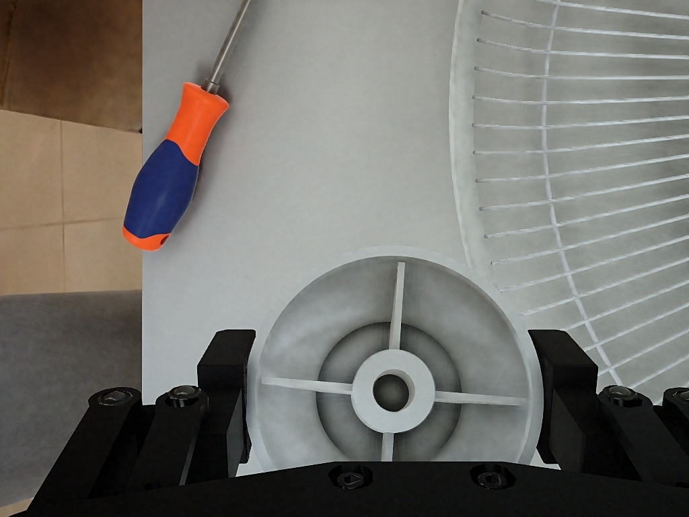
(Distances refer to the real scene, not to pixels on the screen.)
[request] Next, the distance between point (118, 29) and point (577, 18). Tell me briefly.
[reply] It's about 1.283 m.
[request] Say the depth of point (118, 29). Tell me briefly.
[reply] 1.425 m, roughly.
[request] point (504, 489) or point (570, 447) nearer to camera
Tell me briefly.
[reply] The closer one is point (504, 489).
